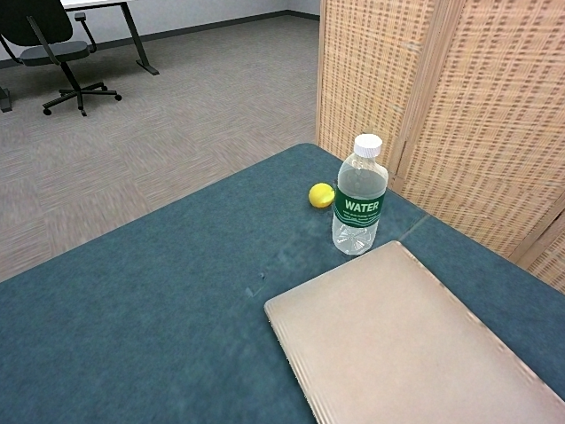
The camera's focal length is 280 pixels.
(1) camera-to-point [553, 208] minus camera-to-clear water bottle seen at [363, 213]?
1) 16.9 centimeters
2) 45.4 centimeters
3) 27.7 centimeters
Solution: 2
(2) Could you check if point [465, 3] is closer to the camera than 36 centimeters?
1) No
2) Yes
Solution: 1
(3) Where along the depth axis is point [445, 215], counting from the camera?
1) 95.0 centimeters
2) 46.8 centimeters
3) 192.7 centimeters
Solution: 1
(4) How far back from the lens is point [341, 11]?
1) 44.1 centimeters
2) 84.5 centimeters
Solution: 2
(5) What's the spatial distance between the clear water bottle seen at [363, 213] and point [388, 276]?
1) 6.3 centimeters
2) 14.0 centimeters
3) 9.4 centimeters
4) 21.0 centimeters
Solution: 3
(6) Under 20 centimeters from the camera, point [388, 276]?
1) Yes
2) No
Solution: 2
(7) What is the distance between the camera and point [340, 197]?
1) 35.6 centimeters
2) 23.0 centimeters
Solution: 1
